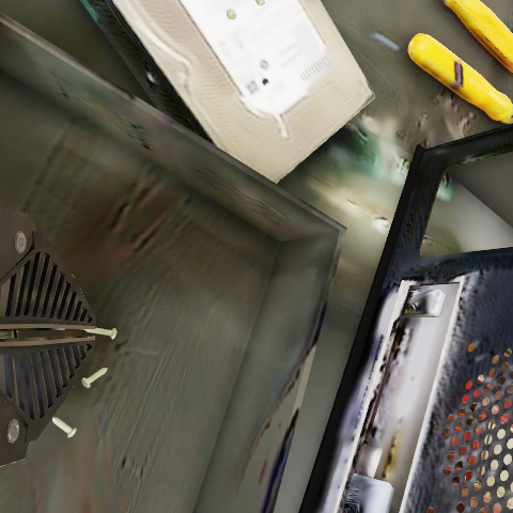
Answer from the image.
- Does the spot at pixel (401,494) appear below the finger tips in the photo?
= yes
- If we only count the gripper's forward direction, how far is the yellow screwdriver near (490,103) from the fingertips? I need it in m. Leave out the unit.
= 0.196
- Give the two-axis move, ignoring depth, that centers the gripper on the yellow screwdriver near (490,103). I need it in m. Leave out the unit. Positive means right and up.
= +0.189, +0.146
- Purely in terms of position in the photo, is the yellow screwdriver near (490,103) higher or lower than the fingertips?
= higher
